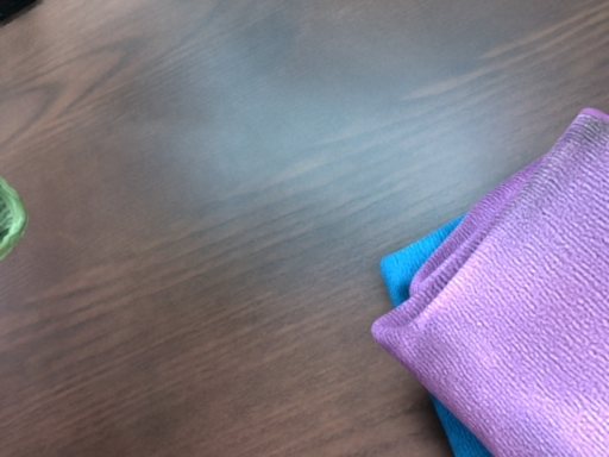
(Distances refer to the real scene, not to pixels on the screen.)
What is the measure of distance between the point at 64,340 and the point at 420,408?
0.864 ft

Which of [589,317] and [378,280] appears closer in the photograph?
[589,317]

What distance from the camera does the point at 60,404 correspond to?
312 mm

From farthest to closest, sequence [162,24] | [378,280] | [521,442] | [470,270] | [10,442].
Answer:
[162,24] → [10,442] → [378,280] → [470,270] → [521,442]

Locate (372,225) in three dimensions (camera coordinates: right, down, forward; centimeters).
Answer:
(4.7, -0.2, 29.9)

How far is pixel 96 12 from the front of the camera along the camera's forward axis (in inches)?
19.23

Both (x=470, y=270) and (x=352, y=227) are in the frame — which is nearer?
(x=470, y=270)

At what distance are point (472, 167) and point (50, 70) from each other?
0.446 m

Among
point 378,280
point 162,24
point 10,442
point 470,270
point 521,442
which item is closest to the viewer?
point 521,442

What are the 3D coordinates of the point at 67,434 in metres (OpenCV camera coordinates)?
(-0.165, 0.143, 0.301)

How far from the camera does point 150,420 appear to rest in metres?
0.288

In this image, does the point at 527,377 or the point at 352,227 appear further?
the point at 352,227

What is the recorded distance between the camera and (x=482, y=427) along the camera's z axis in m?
0.178

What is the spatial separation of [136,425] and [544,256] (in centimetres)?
26.7

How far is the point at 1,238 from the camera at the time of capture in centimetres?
10.4

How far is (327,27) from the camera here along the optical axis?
382 mm

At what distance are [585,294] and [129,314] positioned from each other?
28.9 centimetres

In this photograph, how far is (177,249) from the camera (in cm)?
33.5

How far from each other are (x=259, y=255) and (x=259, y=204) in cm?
4.2

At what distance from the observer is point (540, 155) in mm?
285

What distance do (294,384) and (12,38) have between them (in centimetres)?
52.9

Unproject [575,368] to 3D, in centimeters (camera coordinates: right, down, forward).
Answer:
(10.7, 5.5, 17.1)

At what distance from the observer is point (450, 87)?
0.324 meters
